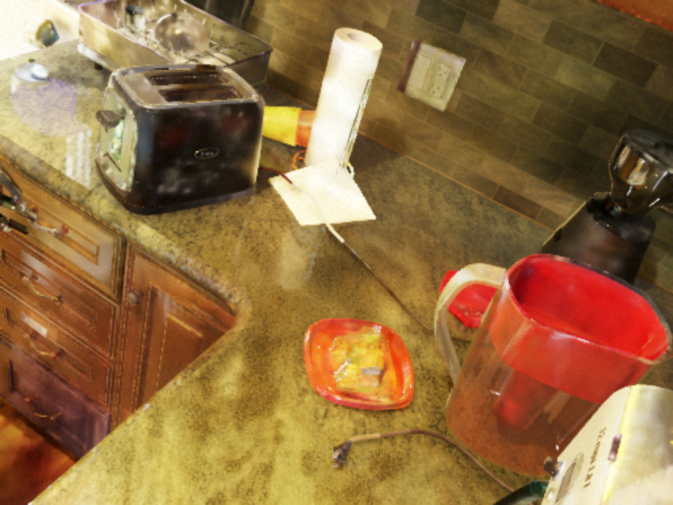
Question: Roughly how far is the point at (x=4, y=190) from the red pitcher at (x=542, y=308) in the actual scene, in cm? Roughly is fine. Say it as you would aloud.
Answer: Ninety-seven centimetres.

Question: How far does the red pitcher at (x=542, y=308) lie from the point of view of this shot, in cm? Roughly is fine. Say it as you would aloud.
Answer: Eighty-four centimetres.

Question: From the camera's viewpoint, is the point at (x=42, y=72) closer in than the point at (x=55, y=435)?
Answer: Yes.

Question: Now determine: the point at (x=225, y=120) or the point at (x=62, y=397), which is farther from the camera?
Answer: The point at (x=62, y=397).

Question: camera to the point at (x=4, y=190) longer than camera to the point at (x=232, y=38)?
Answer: No.

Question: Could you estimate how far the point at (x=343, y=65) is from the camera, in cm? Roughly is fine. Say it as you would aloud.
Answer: One hundred ten centimetres.

